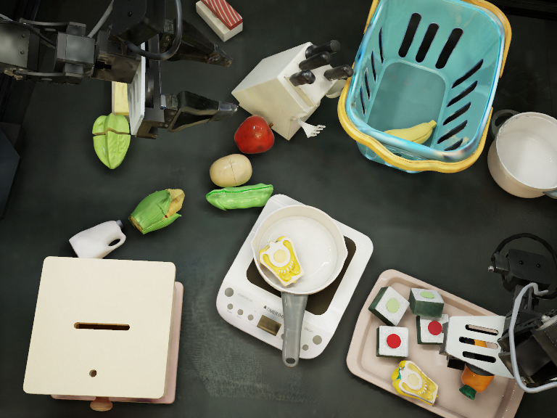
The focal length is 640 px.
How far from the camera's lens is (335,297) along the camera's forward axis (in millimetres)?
810

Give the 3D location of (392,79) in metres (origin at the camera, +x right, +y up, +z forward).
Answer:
(0.172, 0.196, 0.964)

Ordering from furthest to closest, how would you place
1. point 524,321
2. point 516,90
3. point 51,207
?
point 516,90
point 51,207
point 524,321

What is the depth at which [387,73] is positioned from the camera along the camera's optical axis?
968mm

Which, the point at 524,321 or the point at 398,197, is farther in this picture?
the point at 398,197

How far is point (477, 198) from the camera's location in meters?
0.907

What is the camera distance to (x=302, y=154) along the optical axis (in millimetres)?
914

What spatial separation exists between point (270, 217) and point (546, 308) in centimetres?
39.5

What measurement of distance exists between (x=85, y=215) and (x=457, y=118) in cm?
53.3

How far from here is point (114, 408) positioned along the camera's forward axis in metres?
0.779

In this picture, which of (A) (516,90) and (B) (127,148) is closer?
(B) (127,148)

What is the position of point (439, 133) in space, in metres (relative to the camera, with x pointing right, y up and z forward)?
(0.235, 0.111, 0.927)

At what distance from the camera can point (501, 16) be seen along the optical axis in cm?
86.5

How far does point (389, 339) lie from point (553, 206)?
32.2 centimetres

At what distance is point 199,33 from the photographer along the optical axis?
2.351 feet

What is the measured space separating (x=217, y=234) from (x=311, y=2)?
0.412 metres

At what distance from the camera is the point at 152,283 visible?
724 mm
